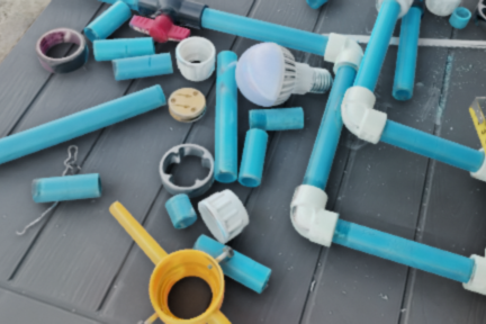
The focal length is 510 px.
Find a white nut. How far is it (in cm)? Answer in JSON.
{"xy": [222, 215], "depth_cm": 42.1}
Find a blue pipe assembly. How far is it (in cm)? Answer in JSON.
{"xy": [343, 108], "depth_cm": 48.3}
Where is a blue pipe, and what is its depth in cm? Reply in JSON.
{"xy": [251, 279], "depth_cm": 41.5}
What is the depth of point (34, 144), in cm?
46.6
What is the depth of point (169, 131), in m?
0.50
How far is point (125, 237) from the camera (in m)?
0.45
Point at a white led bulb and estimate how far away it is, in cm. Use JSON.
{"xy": [273, 74], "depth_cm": 47.9}
